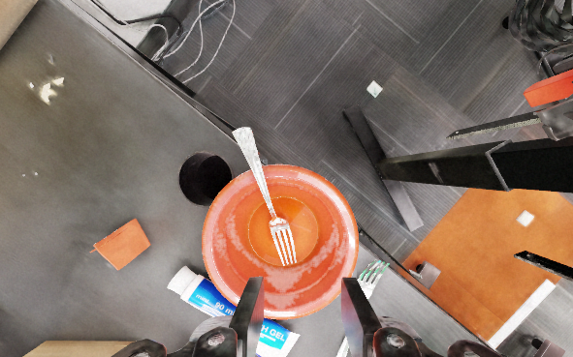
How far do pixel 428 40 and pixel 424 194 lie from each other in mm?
702

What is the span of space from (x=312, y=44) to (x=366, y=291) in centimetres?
104.9

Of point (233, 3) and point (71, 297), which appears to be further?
point (233, 3)

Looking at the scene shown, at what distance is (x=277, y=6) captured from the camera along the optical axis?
3.320 ft

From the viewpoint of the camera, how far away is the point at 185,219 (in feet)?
0.99

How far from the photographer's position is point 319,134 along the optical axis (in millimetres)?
1019

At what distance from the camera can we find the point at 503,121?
22.2cm

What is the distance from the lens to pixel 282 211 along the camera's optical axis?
29.1cm

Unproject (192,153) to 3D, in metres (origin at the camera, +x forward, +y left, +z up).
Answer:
(0.296, 0.124, 0.033)

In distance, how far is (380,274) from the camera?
276mm

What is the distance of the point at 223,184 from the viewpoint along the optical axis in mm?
347

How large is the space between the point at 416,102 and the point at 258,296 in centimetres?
114.8

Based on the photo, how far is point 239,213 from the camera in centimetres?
27.2

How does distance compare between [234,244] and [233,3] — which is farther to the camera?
[233,3]

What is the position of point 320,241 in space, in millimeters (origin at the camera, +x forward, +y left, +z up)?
(284, -45, -83)

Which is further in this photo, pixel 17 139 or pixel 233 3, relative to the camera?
pixel 233 3

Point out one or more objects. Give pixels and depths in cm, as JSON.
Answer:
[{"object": "fork", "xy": [249, 144], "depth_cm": 21.4}]

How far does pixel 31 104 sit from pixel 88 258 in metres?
0.22
